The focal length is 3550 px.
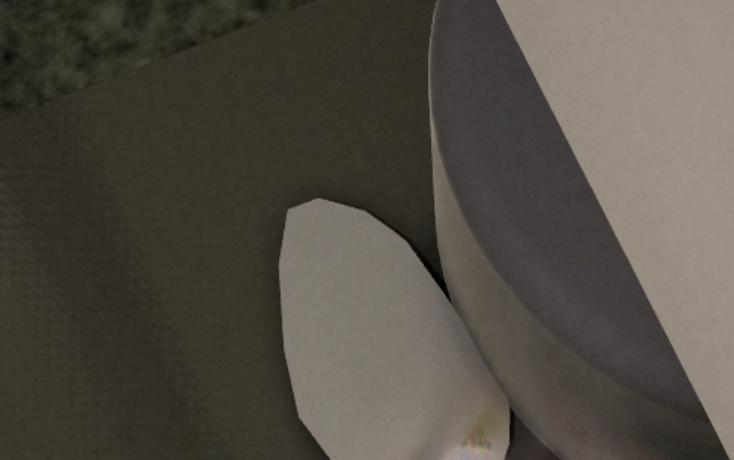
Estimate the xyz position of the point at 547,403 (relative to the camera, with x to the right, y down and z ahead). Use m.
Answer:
(0.064, 0.061, 1.259)

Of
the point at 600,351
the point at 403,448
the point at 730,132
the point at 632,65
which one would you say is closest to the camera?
the point at 730,132

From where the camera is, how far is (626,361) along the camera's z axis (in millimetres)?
1183

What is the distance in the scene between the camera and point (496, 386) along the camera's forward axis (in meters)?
1.300

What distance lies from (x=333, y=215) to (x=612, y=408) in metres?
0.171

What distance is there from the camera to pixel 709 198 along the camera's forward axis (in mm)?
703

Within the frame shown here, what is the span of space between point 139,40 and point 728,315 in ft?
2.233

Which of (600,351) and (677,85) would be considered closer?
(677,85)

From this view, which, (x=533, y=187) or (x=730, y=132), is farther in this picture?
(x=533, y=187)

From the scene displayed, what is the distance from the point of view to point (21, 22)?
1.379m

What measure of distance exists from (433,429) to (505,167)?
0.126m

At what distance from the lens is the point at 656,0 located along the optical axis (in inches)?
27.01

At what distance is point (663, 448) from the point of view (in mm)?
1223

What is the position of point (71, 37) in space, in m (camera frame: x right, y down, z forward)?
(-0.115, -0.074, 1.377)

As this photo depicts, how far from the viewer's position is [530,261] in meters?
1.195

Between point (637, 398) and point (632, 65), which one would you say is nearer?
point (632, 65)

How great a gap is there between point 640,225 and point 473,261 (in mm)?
470

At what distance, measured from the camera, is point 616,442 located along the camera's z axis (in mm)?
1242

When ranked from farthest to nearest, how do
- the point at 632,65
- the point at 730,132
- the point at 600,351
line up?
the point at 600,351 → the point at 632,65 → the point at 730,132

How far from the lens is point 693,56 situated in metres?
0.676

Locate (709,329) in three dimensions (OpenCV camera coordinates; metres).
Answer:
(0.072, 0.021, 0.740)

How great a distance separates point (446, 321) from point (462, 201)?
10.4 centimetres

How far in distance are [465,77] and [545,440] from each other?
0.151 metres
